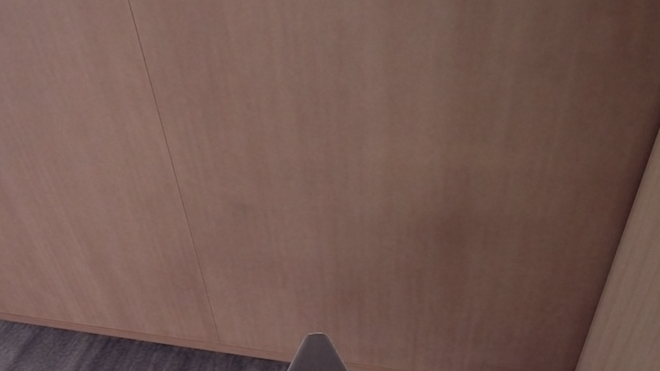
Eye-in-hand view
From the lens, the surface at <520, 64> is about 429mm away.
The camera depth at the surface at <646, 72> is 410mm.
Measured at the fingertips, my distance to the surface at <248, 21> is 402mm.
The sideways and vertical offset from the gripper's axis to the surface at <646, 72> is 255mm to the right and 18mm down.
